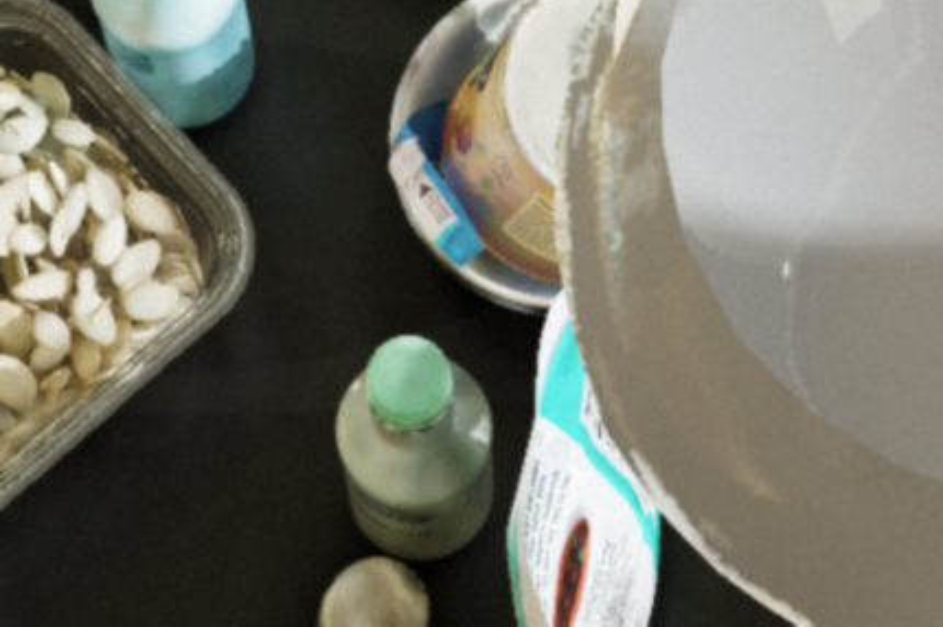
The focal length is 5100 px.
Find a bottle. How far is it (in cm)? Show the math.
Position in the image: (450, 479)
Edges: (344, 471), (490, 451)
Span in the image = √((490 − 344)² + (471 − 451)²) = 147 px
Real span ≈ 4.6 cm
Distance = focal length × real span ÷ span in the image = 5100 × 4.6 ÷ 147 = 159.6 cm
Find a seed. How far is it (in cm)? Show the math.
Position in the image: (40, 288)
Edges: (13, 291), (71, 281)
Span in the image = √((71 − 13)² + (291 − 281)²) = 59 px
Real span ≈ 1.9 cm
Distance = focal length × real span ÷ span in the image = 5100 × 1.9 ÷ 59 = 164.2 cm
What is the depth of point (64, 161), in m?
1.655
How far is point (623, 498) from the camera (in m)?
1.576
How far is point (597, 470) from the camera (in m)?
1.553
